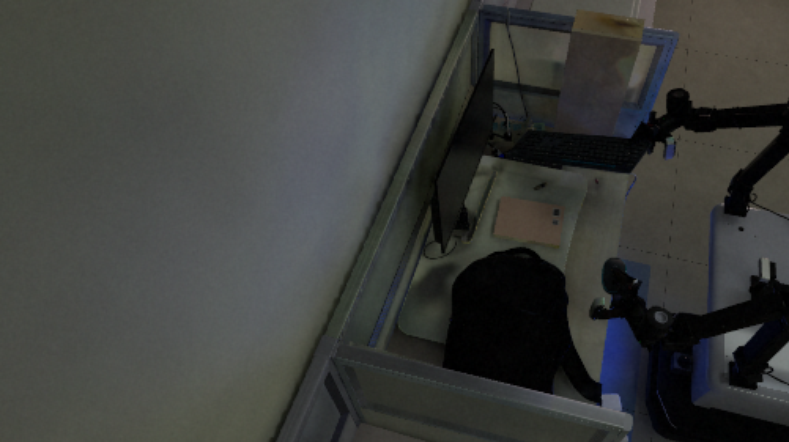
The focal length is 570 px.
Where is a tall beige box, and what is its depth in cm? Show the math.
Position in the image: (610, 60)
Edge pixels: (564, 68), (629, 81)
Size in pixels = sqrt((629 - 564)^2 + (81 - 68)^2) = 66 px
Actual size: about 20.6 cm
Distance from the camera = focal length * actual size / size in pixels = 570 * 20.6 / 66 = 177.9 cm
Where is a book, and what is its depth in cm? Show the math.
Position in the image: (515, 225)
Edge pixels: (497, 216), (562, 227)
Size in pixels = sqrt((562 - 497)^2 + (227 - 216)^2) = 66 px
Actual size: about 20.8 cm
Distance from the camera = focal length * actual size / size in pixels = 570 * 20.8 / 66 = 179.6 cm
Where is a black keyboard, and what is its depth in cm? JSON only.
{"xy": [611, 148], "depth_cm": 175.9}
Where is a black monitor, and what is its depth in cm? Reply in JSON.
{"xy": [452, 165], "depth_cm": 155.6}
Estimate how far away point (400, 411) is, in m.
1.428
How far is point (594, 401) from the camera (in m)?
1.565
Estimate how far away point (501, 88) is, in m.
2.103
